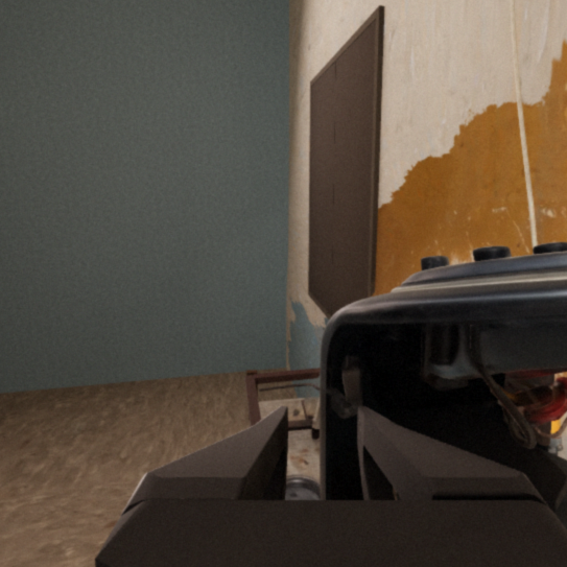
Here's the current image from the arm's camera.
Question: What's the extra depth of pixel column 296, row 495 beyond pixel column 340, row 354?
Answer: 95.4 centimeters

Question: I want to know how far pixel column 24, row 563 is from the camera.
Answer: 156.7 centimeters

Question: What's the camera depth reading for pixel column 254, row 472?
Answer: 8.1 centimeters

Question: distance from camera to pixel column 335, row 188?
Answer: 158.2 centimeters

